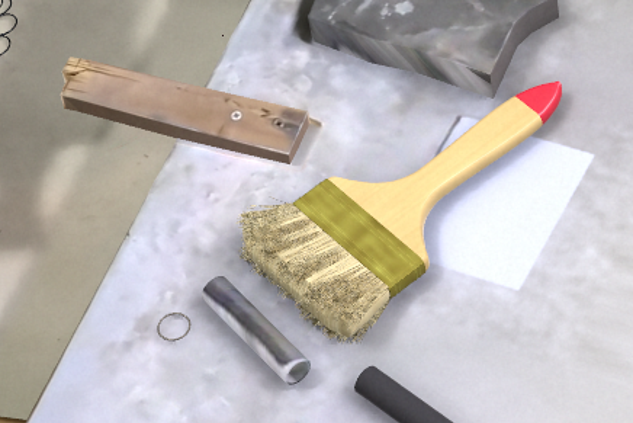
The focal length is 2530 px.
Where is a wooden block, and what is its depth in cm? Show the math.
Pixel: (190, 122)
Endpoints: (176, 137), (189, 84)
Apparent span = √((189 − 176)² + (137 − 84)²) = 55 px
Physical span ≈ 3.0 cm
Distance from the camera = focal length × physical span ÷ apparent span = 2530 × 3.0 ÷ 55 = 138.0 cm
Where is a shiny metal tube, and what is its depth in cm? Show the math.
Pixel: (250, 333)
Endpoints: (207, 282), (303, 377)
Apparent span = √((303 − 207)² + (377 − 282)²) = 135 px
Physical span ≈ 7.0 cm
Distance from the camera = focal length × physical span ÷ apparent span = 2530 × 7.0 ÷ 135 = 131.2 cm
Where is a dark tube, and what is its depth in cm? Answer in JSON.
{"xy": [404, 400], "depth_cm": 120.1}
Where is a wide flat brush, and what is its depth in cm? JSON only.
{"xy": [340, 255], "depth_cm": 125.8}
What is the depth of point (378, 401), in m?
1.208
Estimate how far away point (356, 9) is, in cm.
135.0
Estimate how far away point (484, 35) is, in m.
1.327
